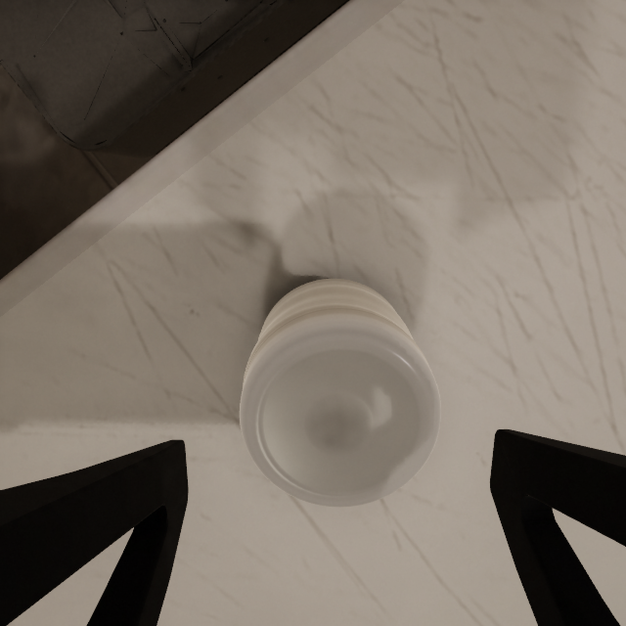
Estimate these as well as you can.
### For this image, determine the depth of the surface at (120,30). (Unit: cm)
59.5 cm.

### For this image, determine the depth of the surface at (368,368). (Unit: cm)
12.0 cm.

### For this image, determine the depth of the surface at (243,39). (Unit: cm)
60.8 cm.

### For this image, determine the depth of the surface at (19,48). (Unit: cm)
60.0 cm.

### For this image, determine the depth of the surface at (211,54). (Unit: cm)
60.1 cm.

